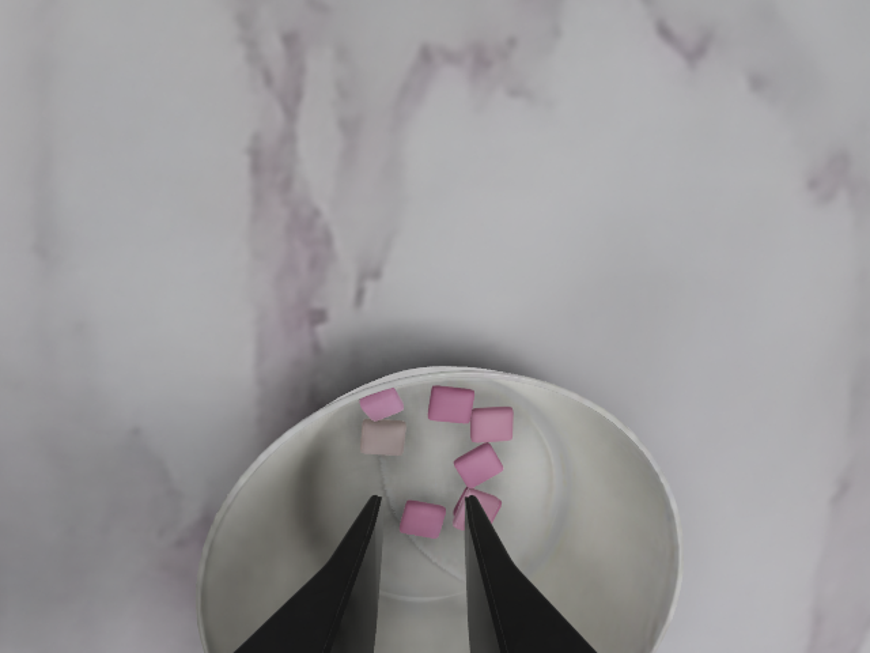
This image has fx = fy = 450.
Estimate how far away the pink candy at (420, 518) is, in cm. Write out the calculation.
Real size ≈ 1.4 cm
Edge pixels: (402, 515), (442, 523)
Size in pixels = sqrt((442 - 402)^2 + (523 - 515)^2) = 41 px
Distance from the camera = focal length * real size / size in pixels = 450 * 1.4 / 41 = 15.4 cm
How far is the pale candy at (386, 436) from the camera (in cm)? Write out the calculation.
Real size ≈ 1.4 cm
Edge pixels: (361, 435), (404, 438)
Size in pixels = sqrt((404 - 361)^2 + (438 - 435)^2) = 43 px
Distance from the camera = focal length * real size / size in pixels = 450 * 1.4 / 43 = 14.7 cm
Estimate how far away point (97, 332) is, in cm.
13.8
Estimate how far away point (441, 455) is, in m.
0.16
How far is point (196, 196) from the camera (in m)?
0.13
